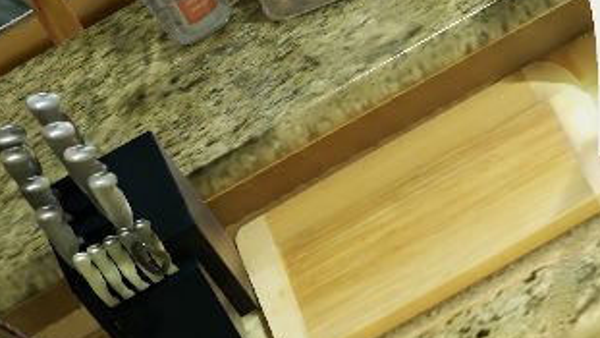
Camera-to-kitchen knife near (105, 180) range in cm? 322 cm
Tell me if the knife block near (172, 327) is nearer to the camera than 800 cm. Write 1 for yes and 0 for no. 1
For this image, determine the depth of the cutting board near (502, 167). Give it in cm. 341 cm
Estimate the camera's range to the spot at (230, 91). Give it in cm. 363 cm
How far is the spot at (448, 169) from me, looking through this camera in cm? 346 cm
